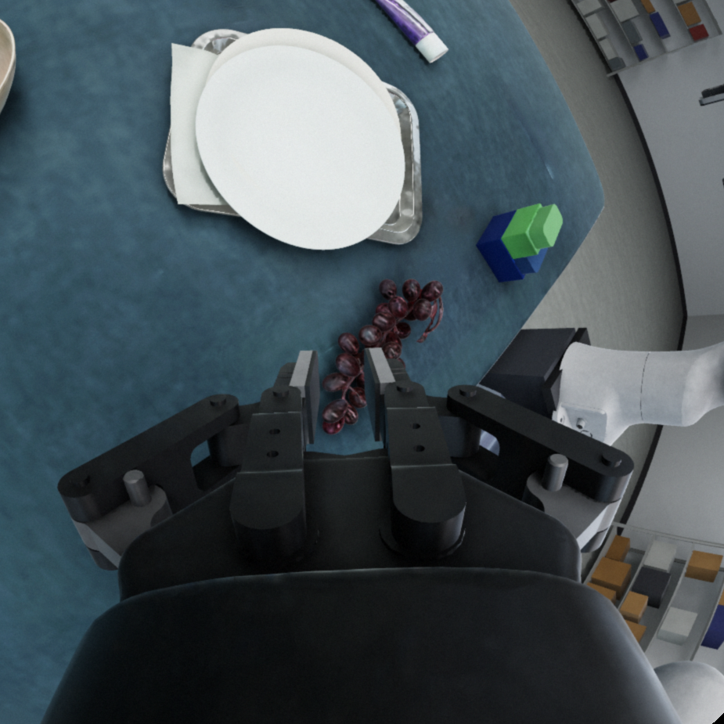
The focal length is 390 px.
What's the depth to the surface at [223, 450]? That's 0.108 m.
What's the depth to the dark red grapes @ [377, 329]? That's 0.328 m.
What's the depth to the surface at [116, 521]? That's 0.068 m.
